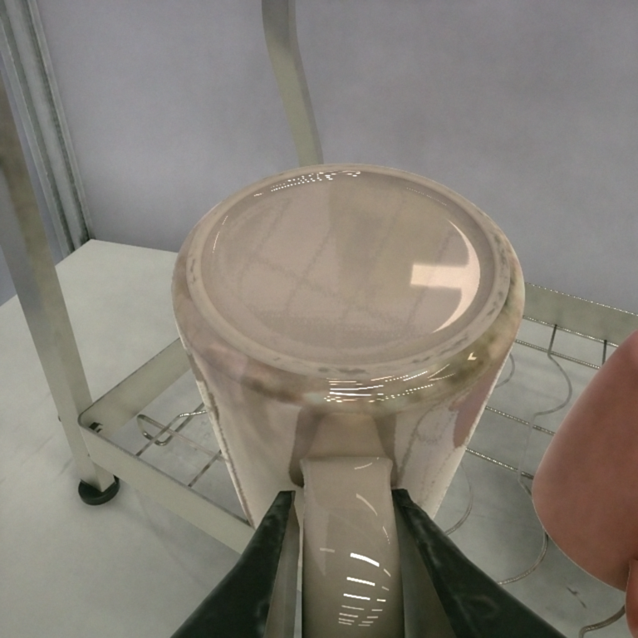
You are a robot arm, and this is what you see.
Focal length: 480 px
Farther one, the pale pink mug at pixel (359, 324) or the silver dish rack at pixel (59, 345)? silver dish rack
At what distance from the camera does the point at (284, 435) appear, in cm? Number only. 10.1
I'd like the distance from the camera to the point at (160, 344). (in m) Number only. 0.422
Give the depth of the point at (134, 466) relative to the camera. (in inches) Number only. 9.3
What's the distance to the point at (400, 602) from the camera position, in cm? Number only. 8.5
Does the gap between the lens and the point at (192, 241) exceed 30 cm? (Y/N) N.
